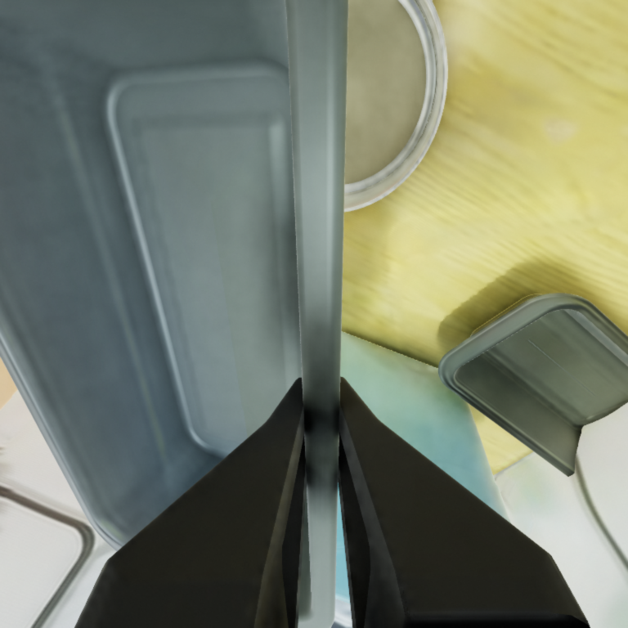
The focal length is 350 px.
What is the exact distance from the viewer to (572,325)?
324 millimetres

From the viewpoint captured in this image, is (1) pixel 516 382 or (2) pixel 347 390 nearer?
(2) pixel 347 390

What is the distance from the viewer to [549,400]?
0.381m

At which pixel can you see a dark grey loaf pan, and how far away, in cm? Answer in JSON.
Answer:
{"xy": [565, 356], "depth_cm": 34.4}

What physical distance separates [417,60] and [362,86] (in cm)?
3.8

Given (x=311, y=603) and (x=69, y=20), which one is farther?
(x=311, y=603)

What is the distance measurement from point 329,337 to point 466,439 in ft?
0.940

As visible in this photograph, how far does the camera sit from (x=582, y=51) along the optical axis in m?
0.218

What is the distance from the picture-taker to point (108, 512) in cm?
17.8

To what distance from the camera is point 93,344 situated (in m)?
0.150

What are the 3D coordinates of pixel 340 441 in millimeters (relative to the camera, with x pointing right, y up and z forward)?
(8, -37, 101)

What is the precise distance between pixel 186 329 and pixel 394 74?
0.723 ft

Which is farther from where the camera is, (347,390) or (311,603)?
(311,603)

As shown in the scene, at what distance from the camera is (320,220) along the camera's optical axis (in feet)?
0.212

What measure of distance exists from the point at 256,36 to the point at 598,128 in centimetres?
26.0

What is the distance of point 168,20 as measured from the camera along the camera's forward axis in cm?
8.8

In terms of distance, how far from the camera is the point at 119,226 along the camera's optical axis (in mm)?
146

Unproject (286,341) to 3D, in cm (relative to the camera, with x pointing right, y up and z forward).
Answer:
(-1.2, -1.2, 15.3)
